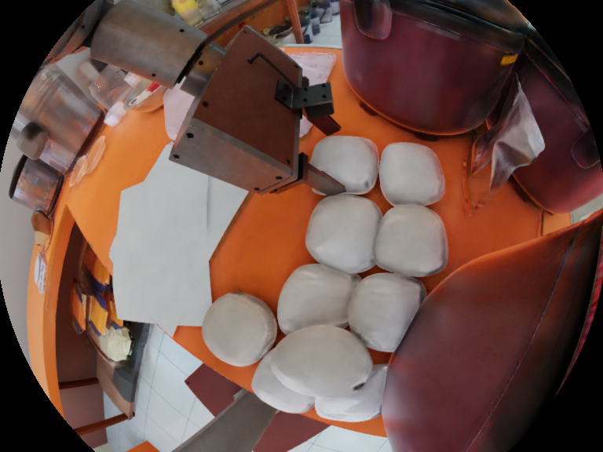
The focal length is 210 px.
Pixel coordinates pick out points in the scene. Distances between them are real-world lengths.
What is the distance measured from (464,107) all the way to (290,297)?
30.6 centimetres

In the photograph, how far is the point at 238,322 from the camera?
0.20 m

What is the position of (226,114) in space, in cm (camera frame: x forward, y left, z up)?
(10.8, 4.5, 6.7)

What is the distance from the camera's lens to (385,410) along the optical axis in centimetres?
12.6

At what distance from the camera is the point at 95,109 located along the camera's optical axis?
0.49 metres

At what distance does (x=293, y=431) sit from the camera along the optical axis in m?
0.59

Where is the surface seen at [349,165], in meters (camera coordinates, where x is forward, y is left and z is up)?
(0.224, -0.054, 0.067)

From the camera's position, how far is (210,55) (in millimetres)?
102

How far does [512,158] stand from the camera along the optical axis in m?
0.12

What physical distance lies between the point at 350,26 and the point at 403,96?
115 mm

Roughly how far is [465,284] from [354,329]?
10.5 centimetres

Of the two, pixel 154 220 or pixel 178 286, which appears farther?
pixel 154 220

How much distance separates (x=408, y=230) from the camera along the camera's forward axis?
0.19 m

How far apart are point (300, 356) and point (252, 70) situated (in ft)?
0.74

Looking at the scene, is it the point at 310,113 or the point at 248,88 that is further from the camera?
the point at 310,113

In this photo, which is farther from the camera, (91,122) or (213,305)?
(91,122)

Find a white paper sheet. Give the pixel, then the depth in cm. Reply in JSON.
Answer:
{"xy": [162, 305], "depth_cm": 25.5}

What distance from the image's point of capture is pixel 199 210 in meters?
0.29

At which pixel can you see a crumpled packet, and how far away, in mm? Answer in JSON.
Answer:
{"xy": [506, 136], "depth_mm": 122}
